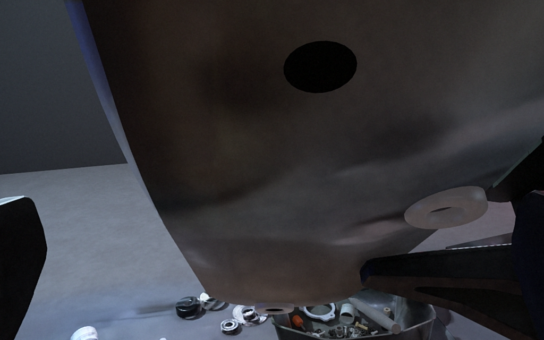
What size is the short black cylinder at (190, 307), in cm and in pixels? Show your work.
Physical span ≈ 8.1 cm
Opposite edges: (175, 307), (201, 307)
Span in pixels = 201 − 175 = 26 px
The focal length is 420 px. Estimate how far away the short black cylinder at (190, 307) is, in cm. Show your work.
Depth = focal length × physical span ÷ span in pixels = 420 × 8.1 ÷ 26 = 130.8 cm
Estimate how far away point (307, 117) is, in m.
0.061
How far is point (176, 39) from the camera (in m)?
0.049
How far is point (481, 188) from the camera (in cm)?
8.6
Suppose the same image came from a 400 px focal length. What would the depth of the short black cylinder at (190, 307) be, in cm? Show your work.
Depth = focal length × physical span ÷ span in pixels = 400 × 8.1 ÷ 26 = 124.6 cm
